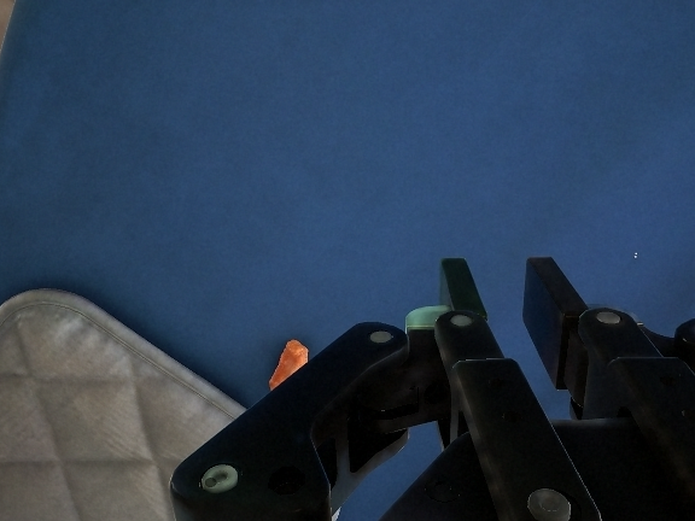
The real-world distance between pixel (385, 263) and pixel (508, 118) is approximately 3 in.
distance from pixel (658, 401) to pixel (255, 263) is roughly 8 in
Seen from the camera, pixel (658, 401) lies at a depth of 4 in.
Pixel (255, 263) lies at roughly 11 in from the camera.
When pixel (63, 387) and pixel (660, 397) are compared by camera distance, the farther is pixel (63, 387).
The camera depth at pixel (286, 116) is 10 in.
Along the camera's viewing axis, pixel (385, 263) is 11 in out.
